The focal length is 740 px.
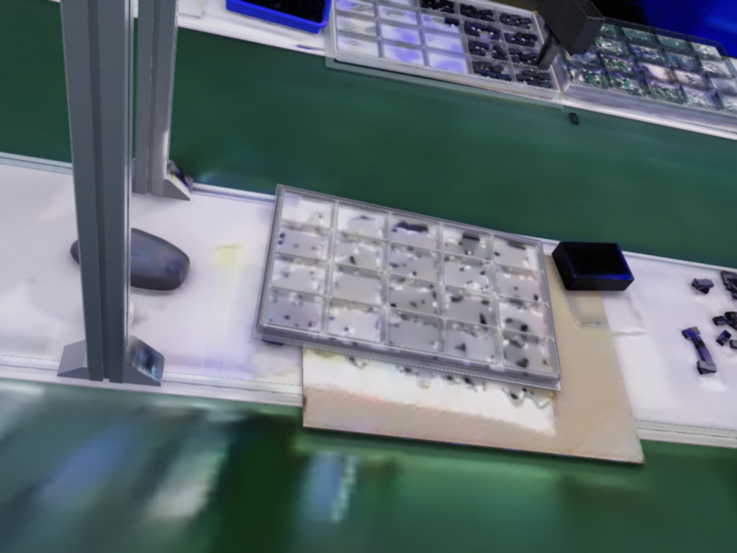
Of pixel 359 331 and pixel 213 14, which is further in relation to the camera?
pixel 213 14

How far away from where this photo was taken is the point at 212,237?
115.7 cm

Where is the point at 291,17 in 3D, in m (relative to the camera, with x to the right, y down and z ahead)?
(-0.158, -0.528, 1.504)

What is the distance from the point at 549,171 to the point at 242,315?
0.73 m

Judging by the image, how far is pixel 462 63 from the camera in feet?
5.22

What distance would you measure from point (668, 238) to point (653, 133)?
32.7 centimetres

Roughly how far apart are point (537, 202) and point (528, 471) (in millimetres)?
559

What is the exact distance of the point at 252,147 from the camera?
51.29 inches

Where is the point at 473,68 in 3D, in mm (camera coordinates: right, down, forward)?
(226, -447, 1581)

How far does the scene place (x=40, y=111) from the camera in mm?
1226

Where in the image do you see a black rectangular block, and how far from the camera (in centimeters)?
(601, 261), 129.4 centimeters

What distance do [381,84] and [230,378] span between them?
75.6 centimetres

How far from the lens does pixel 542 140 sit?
1.53 metres

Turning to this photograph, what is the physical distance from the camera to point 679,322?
51.59 inches

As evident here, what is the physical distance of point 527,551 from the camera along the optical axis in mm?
983

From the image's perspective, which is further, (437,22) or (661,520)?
(437,22)

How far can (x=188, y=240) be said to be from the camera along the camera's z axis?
3.741 ft

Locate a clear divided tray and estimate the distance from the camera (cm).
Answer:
(346, 34), 153.8 cm

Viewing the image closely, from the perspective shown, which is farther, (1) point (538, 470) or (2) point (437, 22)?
(2) point (437, 22)
